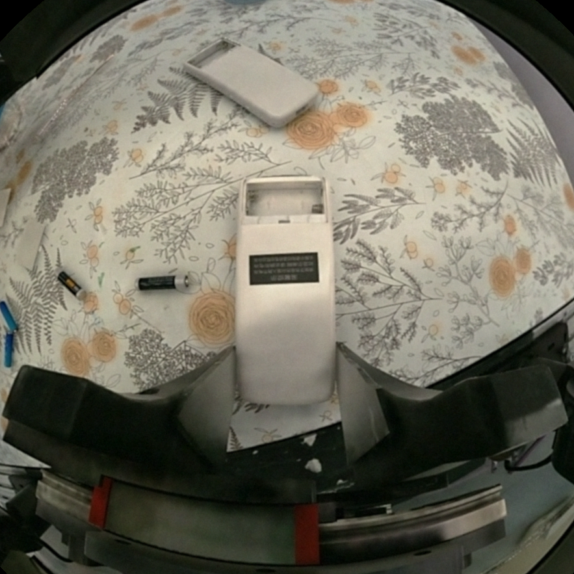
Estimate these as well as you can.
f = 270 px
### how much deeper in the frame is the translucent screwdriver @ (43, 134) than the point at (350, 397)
81 mm

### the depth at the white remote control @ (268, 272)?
143 mm

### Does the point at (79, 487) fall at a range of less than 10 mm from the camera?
no

